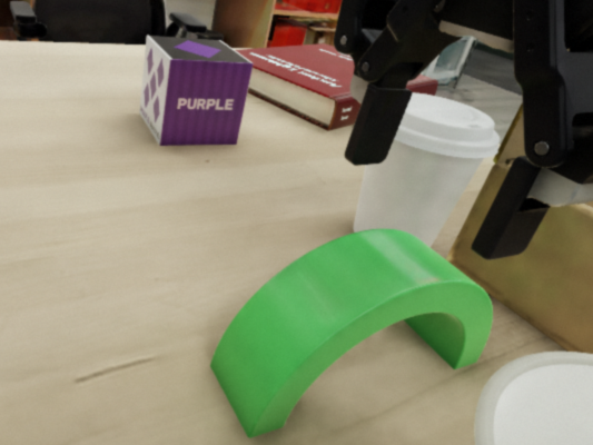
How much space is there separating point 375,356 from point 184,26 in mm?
1494

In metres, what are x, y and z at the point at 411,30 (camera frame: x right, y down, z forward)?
(0.042, -0.074, 0.194)

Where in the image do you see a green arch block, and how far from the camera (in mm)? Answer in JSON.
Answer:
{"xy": [379, 294], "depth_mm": 212}

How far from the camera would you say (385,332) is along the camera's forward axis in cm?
29.9

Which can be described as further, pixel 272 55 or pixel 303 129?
pixel 272 55

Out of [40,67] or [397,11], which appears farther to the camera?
[40,67]

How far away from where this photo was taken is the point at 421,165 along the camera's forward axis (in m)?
0.324

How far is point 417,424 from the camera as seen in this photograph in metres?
0.250

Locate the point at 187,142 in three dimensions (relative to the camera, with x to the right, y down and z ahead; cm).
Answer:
(-10.4, -7.5, 44.1)

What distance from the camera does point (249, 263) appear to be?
0.317m

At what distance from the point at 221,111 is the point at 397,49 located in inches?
10.41

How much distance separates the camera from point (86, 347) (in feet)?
0.737

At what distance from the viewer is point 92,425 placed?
195mm

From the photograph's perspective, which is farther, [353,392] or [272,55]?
[272,55]

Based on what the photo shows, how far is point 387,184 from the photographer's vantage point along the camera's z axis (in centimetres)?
34.1

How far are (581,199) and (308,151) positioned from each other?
0.342m

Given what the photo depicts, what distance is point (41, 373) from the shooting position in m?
0.206

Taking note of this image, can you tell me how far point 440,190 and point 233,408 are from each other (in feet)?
0.631
